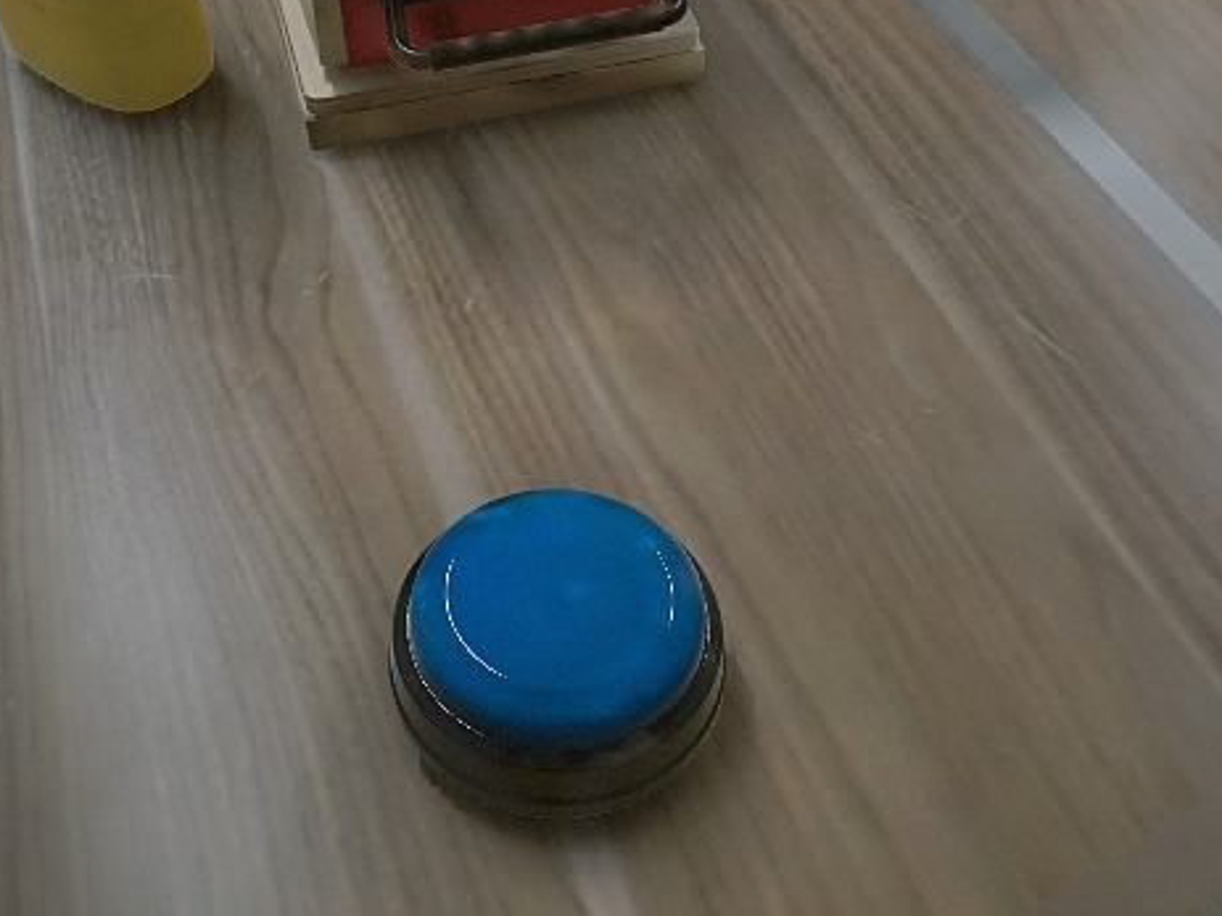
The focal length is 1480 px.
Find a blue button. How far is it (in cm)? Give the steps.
Position in the image: (618, 621)
Edges: (387, 653), (725, 653)
Size in the image = 725 - 387 = 338 px
Actual size ~ 8.4 cm
Distance from the camera = focal length * actual size / size in the image = 1480 * 8.4 / 338 = 36.8 cm
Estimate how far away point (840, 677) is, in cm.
39.1
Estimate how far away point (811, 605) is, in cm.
40.6
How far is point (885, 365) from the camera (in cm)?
46.3
